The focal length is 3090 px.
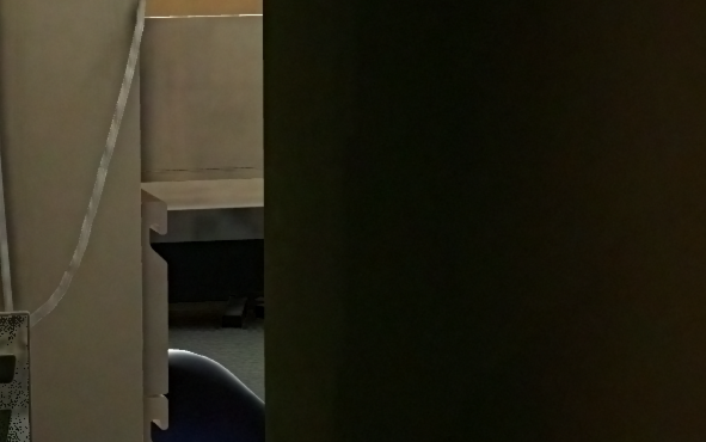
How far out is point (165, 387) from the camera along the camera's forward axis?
2.228 metres

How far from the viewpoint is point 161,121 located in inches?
87.40

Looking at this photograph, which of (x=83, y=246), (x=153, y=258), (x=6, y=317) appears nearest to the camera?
(x=6, y=317)

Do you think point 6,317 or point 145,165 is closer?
point 6,317

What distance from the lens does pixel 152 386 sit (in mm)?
2226

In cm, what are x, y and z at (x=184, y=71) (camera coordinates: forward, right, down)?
(222.0, -12.1, -10.8)

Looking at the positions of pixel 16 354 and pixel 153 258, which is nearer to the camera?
pixel 16 354

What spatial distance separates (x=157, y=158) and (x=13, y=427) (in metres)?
0.362

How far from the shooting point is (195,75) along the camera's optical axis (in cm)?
222.3

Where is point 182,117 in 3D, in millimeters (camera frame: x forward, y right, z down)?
(2224, -123, -74)

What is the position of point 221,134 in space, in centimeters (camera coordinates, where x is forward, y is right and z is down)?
(223.3, -9.5, -6.3)

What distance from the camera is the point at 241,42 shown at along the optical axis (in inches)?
87.74

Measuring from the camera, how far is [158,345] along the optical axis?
2.223 metres

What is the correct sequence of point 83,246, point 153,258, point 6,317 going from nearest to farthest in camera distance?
point 6,317
point 83,246
point 153,258

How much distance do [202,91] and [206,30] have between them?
44 mm

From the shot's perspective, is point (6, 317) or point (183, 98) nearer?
point (6, 317)

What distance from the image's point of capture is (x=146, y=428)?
2.229 m

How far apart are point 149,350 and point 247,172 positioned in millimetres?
148

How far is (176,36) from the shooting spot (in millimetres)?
2215

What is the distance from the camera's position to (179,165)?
222.8 cm

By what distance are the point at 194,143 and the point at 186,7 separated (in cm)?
36.1

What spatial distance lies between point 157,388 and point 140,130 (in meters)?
0.186

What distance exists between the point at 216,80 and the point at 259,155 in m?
0.064
